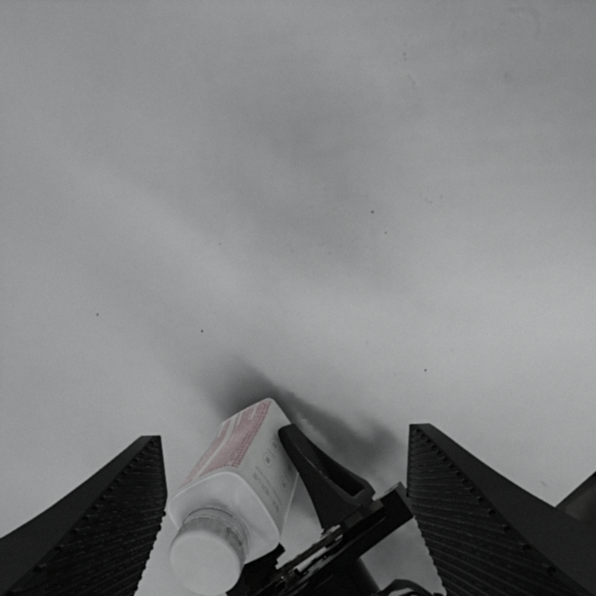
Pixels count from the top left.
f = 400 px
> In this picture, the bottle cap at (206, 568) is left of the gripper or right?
Left, no doubt.
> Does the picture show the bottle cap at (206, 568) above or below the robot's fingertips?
The bottle cap at (206, 568) appears below the robot's fingertips in the picture.
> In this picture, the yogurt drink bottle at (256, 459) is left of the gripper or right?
Left, no doubt.
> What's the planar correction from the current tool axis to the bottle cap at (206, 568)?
Move 42 mm to the left and 113 mm down.
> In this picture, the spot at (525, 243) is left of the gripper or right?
Right, no doubt.
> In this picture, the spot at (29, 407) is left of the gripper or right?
Left, no doubt.
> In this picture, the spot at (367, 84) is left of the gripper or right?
Right, no doubt.
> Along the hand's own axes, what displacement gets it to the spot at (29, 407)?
Measured from the fingertips in gripper coordinates, the spot at (29, 407) lies 278 mm to the left, 144 mm down and 297 mm forward.
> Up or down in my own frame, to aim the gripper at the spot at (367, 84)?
To aim directly at the spot at (367, 84), the end effector must shift, in its own frame, up.
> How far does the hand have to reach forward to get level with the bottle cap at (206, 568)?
69 mm more.
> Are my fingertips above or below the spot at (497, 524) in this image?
The fingertips appear above the spot at (497, 524) in the image.
